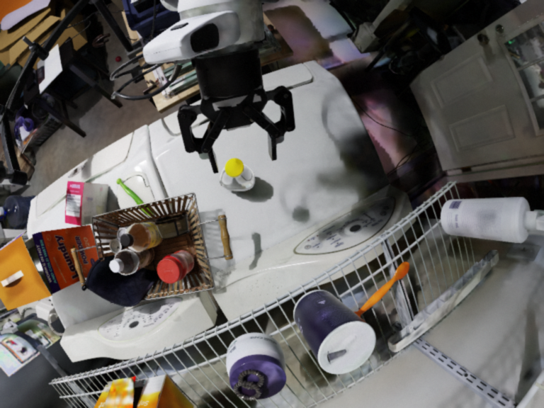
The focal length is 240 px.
**Tell me the distance between the camera and the white bottle near (517,219).
A: 504 mm
B: 231 mm**
B: 231 mm

**distance from camera to the black furniture near (66,58)?
A: 254 mm
B: 800 mm
C: 546 mm
D: 372 mm**
B: 800 mm

**What's the range from the camera to the canister near (338,354)?
A: 252 mm
B: 426 mm**
A: 252 mm

**Work out how far the canister near (338,354) is from the white appliance near (93,166).
A: 883 mm
B: 1731 mm**
A: 883 mm

**For this image, determine the depth of the slatted basket near (159,251).
A: 435 mm
B: 634 mm**
B: 634 mm

